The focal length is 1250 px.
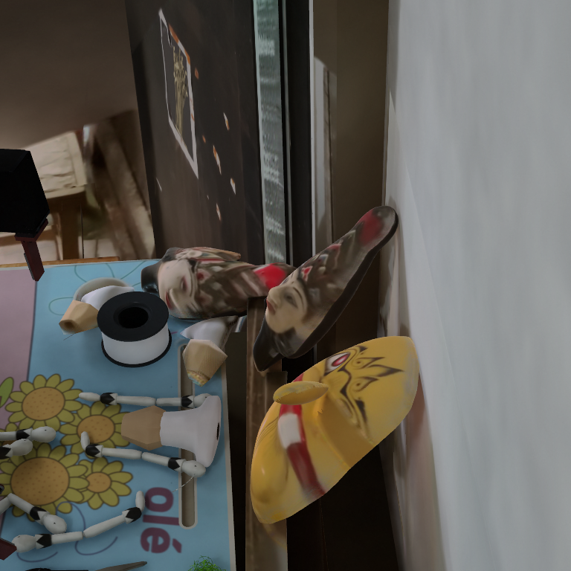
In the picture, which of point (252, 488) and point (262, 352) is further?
point (262, 352)

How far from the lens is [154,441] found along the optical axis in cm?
137.7

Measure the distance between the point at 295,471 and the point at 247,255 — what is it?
579 millimetres

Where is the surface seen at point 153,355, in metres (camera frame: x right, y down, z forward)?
(-0.158, 0.083, 1.496)

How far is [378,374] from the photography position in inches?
47.40

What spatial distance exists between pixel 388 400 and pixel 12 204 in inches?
19.92

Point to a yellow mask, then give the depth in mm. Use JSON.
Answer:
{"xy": [296, 433], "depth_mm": 1201}

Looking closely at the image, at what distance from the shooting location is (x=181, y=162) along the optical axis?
6.359 ft

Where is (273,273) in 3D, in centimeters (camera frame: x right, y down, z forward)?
(-1.4, -1.5, 150.8)

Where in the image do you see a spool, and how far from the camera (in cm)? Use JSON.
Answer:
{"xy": [118, 320], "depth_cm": 150.4}

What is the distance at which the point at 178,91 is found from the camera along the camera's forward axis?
1.82m

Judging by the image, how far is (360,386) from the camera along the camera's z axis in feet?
3.93

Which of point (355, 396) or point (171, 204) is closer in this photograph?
point (355, 396)

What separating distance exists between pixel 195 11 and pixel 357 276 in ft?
1.62

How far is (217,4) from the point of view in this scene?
152.2 centimetres

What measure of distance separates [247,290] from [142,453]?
0.25m

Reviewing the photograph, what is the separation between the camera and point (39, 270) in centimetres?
149.9

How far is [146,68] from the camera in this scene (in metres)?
1.98

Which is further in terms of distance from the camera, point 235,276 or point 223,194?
point 223,194
